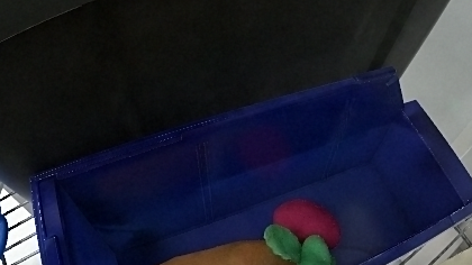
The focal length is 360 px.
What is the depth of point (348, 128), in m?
0.307
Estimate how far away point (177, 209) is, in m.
0.299
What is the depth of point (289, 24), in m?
0.235
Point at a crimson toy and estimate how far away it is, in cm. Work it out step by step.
Pixel: (293, 229)
Endpoints: (275, 210), (335, 263)
Size in pixels = √((335 - 275)² + (263 - 210)²) = 80 px
Physical size ≈ 6.9 cm
Depth = focal length · physical size / size in pixels = 360 · 6.9 / 80 = 31.1 cm
